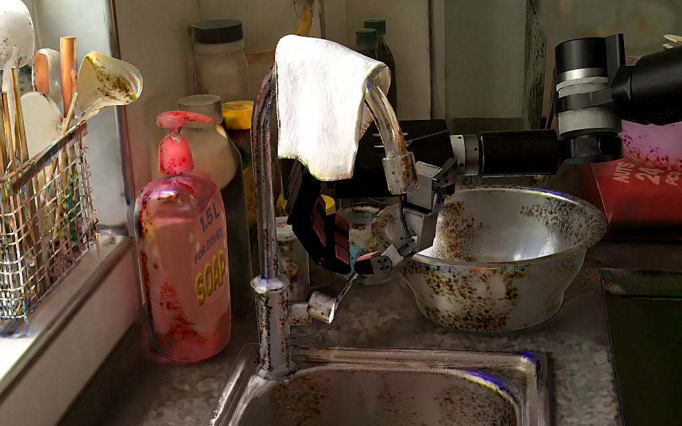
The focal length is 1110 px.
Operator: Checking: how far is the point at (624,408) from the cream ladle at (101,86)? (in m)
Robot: approx. 0.85 meters
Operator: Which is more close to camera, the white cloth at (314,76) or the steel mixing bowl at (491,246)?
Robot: the white cloth
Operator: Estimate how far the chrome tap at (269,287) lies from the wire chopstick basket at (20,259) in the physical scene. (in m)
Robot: approx. 0.28 meters
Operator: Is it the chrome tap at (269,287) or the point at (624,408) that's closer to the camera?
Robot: the chrome tap at (269,287)
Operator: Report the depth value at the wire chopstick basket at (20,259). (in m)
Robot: approx. 1.04 meters
